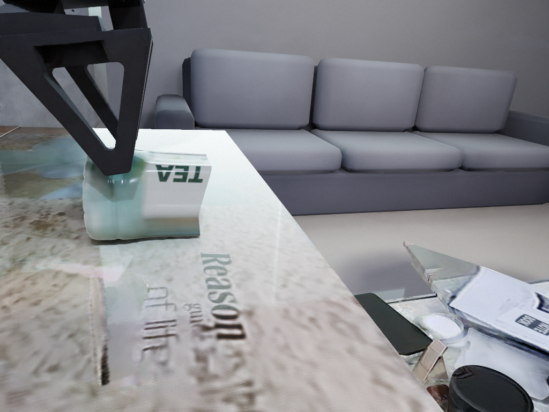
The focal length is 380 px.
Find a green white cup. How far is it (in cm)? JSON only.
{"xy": [168, 194], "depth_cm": 25.8}
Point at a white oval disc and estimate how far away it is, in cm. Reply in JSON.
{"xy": [430, 323], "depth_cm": 65.4}
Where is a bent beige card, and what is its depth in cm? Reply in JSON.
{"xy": [432, 362], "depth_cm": 52.9}
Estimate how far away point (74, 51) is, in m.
0.18
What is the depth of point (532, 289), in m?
0.74
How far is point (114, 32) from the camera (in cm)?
17.6
